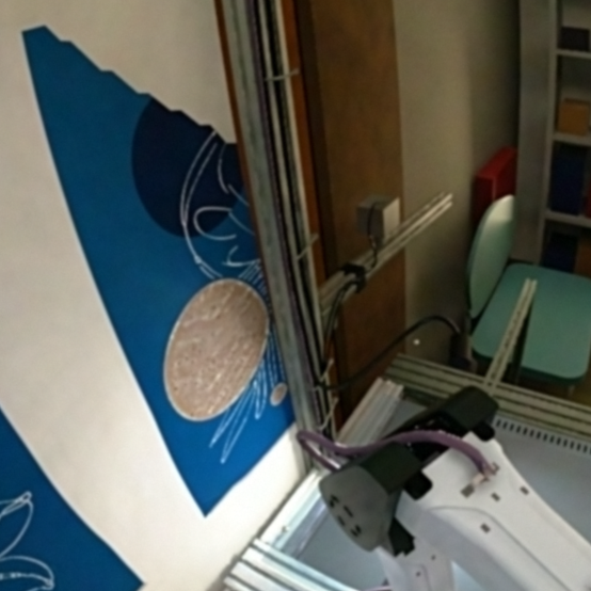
Question: What depth would a depth sensor at the camera report for the surface at x=390, y=264 in mm? Digits only.
Answer: 1187

Question: What depth would a depth sensor at the camera report for the surface at x=50, y=495 in mm? Digits only.
Answer: 385

Question: What depth would a depth sensor at the camera report for the surface at x=531, y=568 in mm? Digits only.
Answer: 180

Question: What depth would a depth sensor at the camera report for the surface at x=434, y=40 in mm? Digits only.
Answer: 1141

Question: What depth would a depth sensor at the camera report for the surface at x=505, y=557 in mm? Digits only.
Answer: 188

Question: What depth would a depth sensor at the camera report for the surface at x=465, y=408 in mm? Digits only.
Answer: 252

Question: Quick one: depth of the surface at x=149, y=184 in mm? Digits only.
Answer: 423

